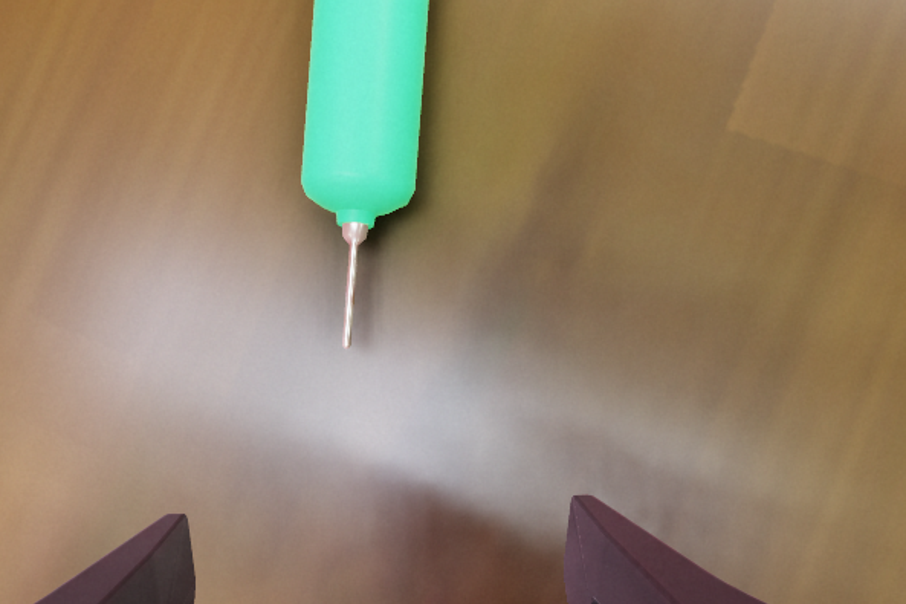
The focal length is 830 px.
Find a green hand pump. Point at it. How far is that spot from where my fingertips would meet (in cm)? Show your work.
Where the fingertips would meet: at (378, 540), depth ≈ 11.8 cm
Green hand pump: at (368, 0), depth ≈ 19.7 cm
Forward = object depth - fingertip depth = 19.7 - 11.8 = 7.9 cm
Right of the fingertips ≈ -0.3 cm
Down from the fingertips ≈ -10.8 cm
Straight-line distance = √(forward² + right² + down²) = √(7.9² + (-0.3)² + (-10.8)²) = 13.4 cm
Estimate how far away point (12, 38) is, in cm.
24.3
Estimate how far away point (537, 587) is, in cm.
20.7
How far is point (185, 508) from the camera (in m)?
0.222
